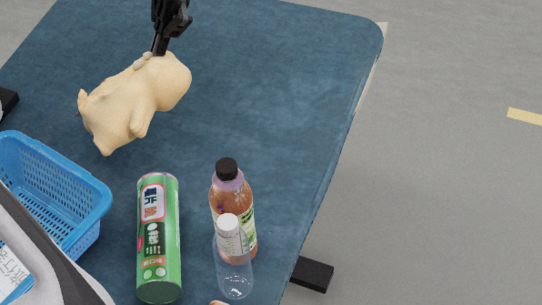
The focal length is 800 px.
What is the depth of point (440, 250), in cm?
207.0
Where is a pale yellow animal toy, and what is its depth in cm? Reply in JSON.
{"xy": [110, 105], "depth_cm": 130.6}
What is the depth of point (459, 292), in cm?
198.4
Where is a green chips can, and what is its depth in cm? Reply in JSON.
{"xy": [157, 268], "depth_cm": 117.9}
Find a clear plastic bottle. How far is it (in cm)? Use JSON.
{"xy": [230, 269], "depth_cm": 113.3}
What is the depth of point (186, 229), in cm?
130.2
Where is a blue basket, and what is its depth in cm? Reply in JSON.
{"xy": [0, 144], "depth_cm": 134.2}
